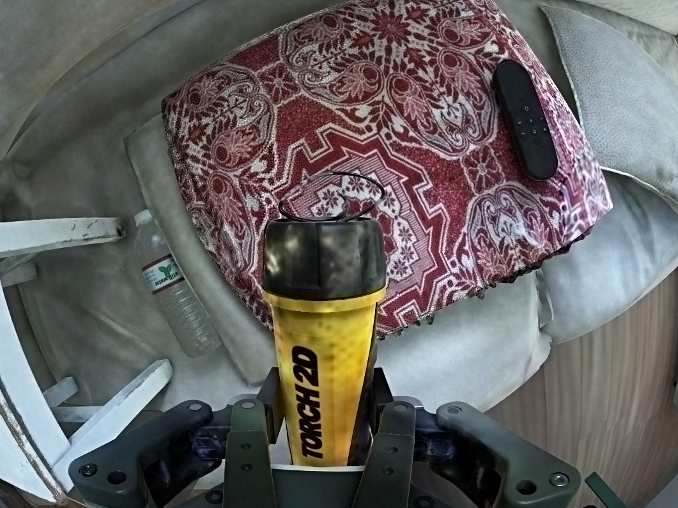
The range offset of the surface at <475, 354> beyond the white chair seen at <11, 365> is 21.2 centimeters.
The white pillow seen at <645, 143> is at a depth of 24.3 centimeters.
Weighing the surface at <529, 64> against the surface at <618, 206> for camera distance, the nearer is the surface at <529, 64>.
A straight line from the white pillow seen at <645, 143> to the surface at <475, 354> would be 37.2 centimeters long.
The black remote seen at <512, 87> appears at a camera distance of 21.2 centimeters.
